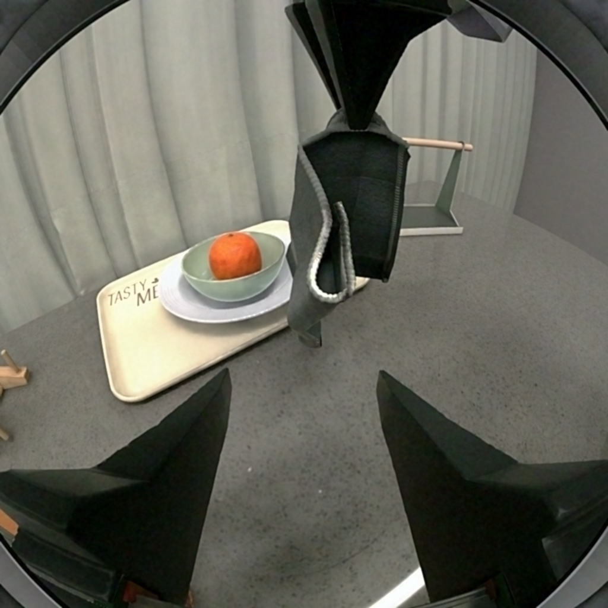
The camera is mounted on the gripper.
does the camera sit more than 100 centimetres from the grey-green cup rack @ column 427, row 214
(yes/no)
No
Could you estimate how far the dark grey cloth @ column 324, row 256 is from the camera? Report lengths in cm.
16.5 centimetres
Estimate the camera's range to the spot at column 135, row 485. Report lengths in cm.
4.4 centimetres
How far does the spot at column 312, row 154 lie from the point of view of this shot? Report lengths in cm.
15.9 centimetres
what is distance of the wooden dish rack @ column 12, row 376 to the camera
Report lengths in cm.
27.8 centimetres
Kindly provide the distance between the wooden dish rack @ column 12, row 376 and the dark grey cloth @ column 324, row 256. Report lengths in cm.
45.9 centimetres
